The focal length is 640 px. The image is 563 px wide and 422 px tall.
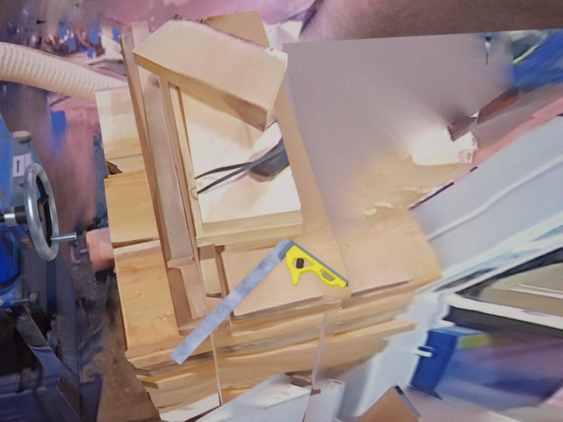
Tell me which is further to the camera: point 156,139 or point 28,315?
point 28,315

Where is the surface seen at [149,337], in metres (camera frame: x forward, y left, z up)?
(1.118, 0.229, -0.220)

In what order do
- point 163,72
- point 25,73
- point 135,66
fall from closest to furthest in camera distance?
point 163,72 → point 135,66 → point 25,73

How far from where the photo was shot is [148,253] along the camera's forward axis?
121.6cm

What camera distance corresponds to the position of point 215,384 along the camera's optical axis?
1.38 metres

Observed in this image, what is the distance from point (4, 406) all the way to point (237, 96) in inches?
48.01

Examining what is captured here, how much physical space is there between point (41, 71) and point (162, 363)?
3.220 feet

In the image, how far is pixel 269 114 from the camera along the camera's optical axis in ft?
3.91

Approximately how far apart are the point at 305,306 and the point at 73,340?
51.43 inches

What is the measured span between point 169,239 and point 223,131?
8.62 inches

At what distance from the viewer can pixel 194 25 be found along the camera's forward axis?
1285 millimetres

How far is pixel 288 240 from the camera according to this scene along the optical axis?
1.15 meters

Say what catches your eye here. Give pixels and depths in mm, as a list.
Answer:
- wooden board (191, 56): 1231 mm

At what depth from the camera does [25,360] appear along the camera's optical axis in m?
1.87

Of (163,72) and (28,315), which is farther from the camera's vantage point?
(28,315)

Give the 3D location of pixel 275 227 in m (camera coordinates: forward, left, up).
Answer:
(1.109, 0.011, -0.028)

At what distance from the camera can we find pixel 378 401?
5.463 ft

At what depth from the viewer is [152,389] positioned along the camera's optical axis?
1.27 m
